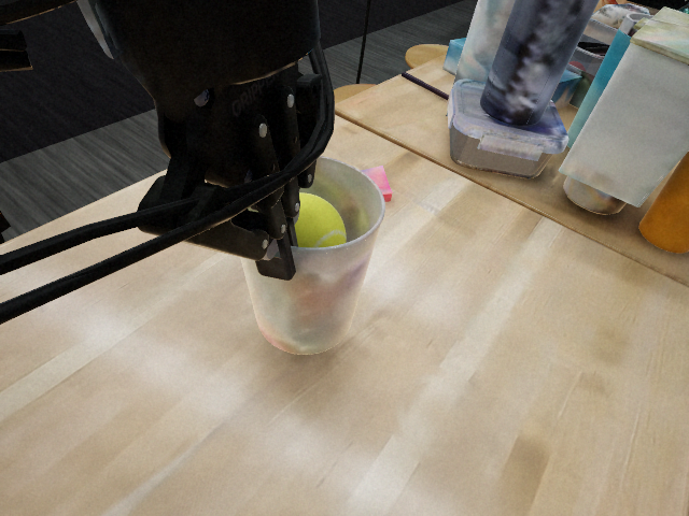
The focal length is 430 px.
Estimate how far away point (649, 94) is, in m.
0.436
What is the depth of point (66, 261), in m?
0.411
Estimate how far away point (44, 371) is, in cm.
33.4
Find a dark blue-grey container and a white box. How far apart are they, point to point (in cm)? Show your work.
Dark blue-grey container: pixel (538, 62), depth ~ 52.7 cm
White box: pixel (627, 155), depth ~ 47.8 cm
Offset across the image ~ 14.5 cm
Depth offset = 52.7 - 47.8 = 4.9 cm
Total distance = sqrt(offset across the image**2 + depth offset**2) = sqrt(14.5**2 + 4.9**2) = 15.3 cm
